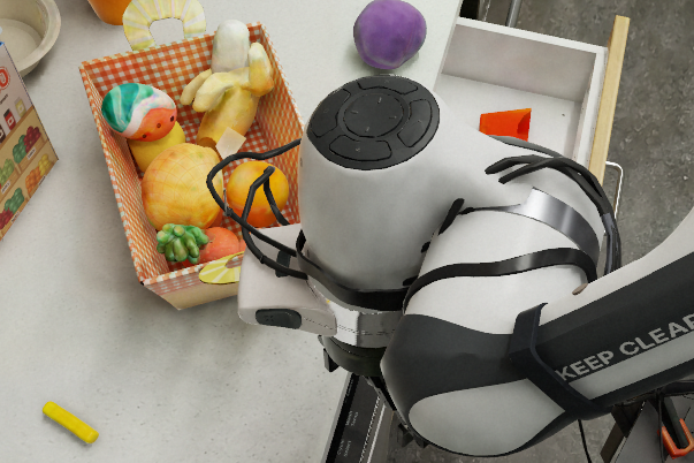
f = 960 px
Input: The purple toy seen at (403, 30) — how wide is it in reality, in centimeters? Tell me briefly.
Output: The purple toy seen at (403, 30) measures 8 centimetres across.
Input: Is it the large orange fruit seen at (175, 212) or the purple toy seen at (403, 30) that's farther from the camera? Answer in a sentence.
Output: Between the large orange fruit seen at (175, 212) and the purple toy seen at (403, 30), the greater distance from the camera belongs to the purple toy.
